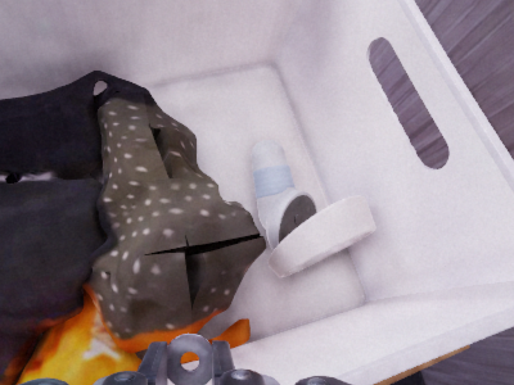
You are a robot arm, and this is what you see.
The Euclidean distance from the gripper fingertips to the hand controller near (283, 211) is 19.5 centimetres.
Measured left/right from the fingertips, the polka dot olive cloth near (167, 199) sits 1.9 centimetres to the left.
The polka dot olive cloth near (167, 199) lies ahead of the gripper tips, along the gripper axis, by 10.8 centimetres.
